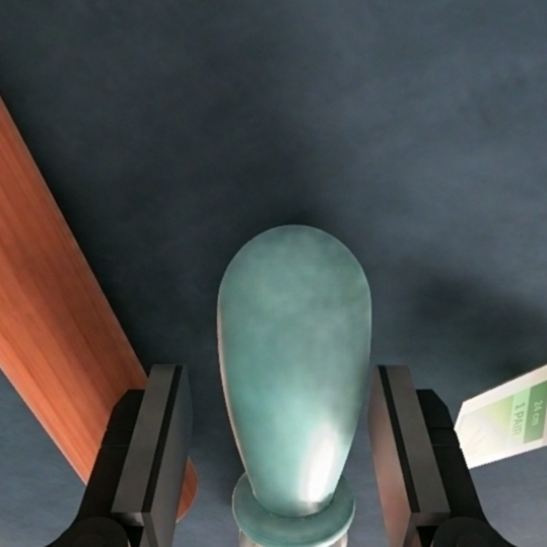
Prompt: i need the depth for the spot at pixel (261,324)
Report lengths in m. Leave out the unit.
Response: 0.101

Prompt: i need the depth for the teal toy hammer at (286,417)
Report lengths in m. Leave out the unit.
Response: 0.106

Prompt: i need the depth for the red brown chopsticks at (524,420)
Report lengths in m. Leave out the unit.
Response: 0.142

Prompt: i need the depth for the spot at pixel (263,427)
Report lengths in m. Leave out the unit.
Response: 0.109

